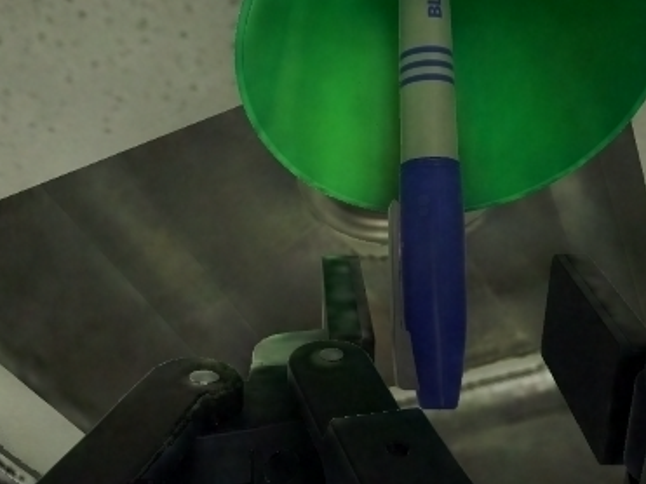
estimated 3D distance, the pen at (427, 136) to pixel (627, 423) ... 3 inches
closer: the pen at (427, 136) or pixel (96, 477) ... Pixel (96, 477)
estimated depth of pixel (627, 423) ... 5 inches
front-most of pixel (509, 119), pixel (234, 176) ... Pixel (509, 119)
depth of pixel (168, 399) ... 4 inches
